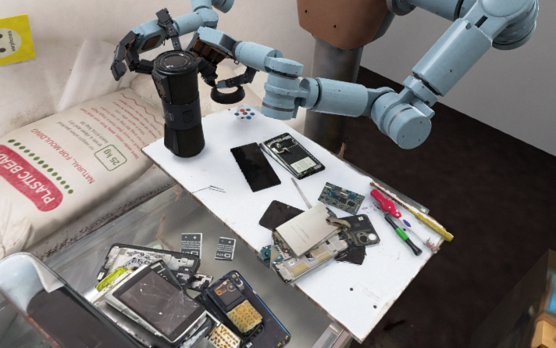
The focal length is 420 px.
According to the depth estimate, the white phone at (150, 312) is 67.5 centimetres from the camera.
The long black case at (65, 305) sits 65.7 centimetres from the camera.
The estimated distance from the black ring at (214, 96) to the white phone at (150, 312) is 50.8 centimetres.
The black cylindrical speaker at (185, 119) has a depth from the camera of 90.2 centimetres.
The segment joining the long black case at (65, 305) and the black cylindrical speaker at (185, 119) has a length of 42.8 centimetres.
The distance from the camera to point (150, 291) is 70.1 centimetres.
